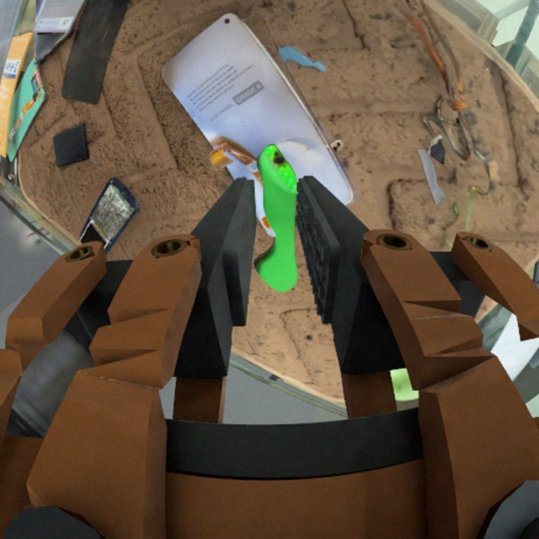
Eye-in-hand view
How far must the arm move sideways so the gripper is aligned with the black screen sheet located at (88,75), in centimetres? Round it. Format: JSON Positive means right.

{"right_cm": -18}

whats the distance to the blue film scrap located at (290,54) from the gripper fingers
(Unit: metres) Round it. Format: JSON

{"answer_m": 0.13}

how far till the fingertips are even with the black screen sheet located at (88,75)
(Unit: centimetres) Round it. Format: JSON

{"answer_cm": 15}

